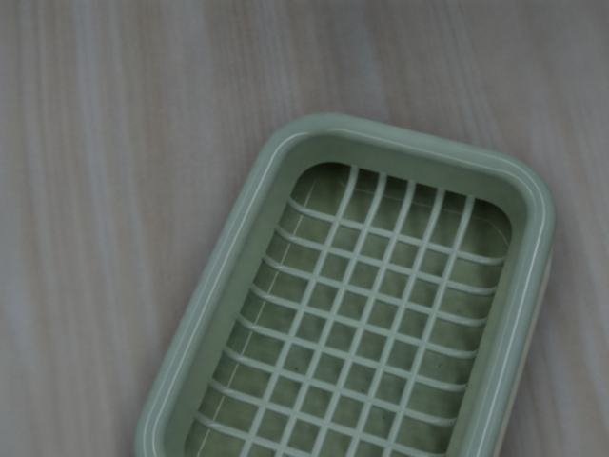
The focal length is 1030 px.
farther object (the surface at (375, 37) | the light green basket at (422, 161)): The surface at (375, 37)
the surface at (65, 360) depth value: 11.9 inches
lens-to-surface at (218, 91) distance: 13.6 inches
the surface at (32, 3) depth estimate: 14.7 inches
